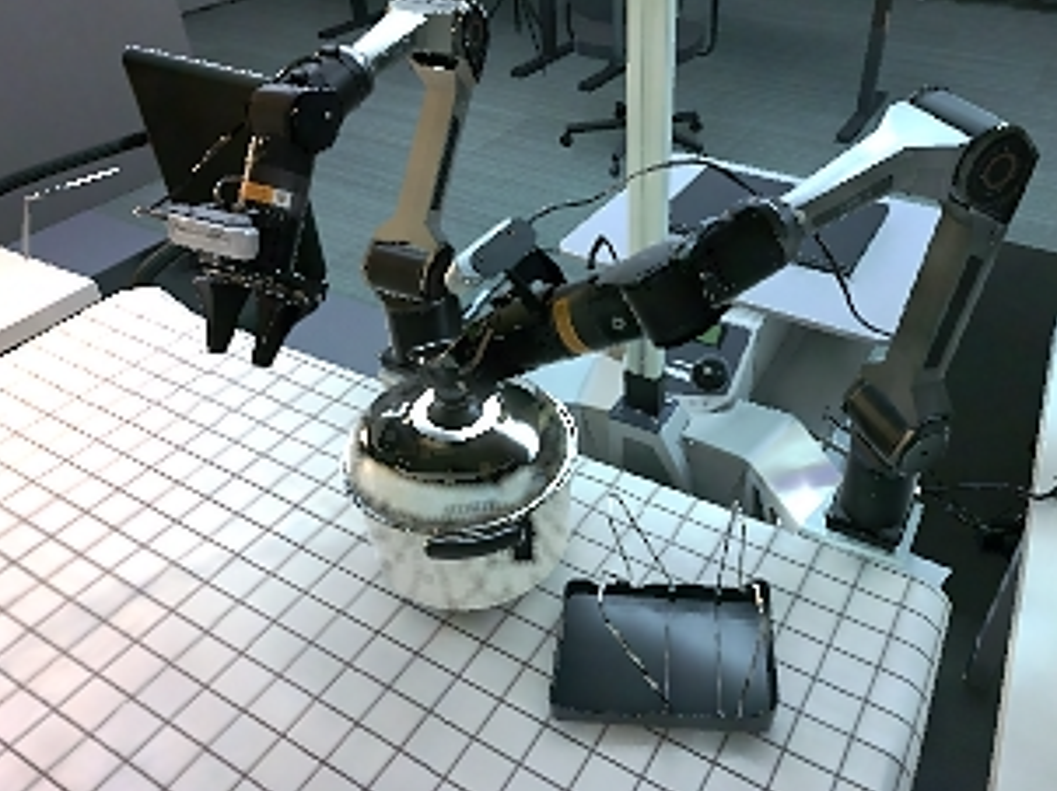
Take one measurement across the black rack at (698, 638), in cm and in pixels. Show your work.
Physical span ≈ 20.2 cm
Edges: (564, 607), (773, 619)
Span in pixels = √((773 - 564)² + (619 - 607)²) = 209 px
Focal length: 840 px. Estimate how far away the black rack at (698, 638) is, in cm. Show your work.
Distance = focal length × physical span / span in pixels = 840 × 20.2 / 209 = 81.2 cm
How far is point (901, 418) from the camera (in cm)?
78.5
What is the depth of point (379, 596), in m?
0.830
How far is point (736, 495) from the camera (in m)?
1.141
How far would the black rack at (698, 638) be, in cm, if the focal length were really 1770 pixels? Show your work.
Distance = focal length × physical span / span in pixels = 1770 × 20.2 / 209 = 171.1 cm
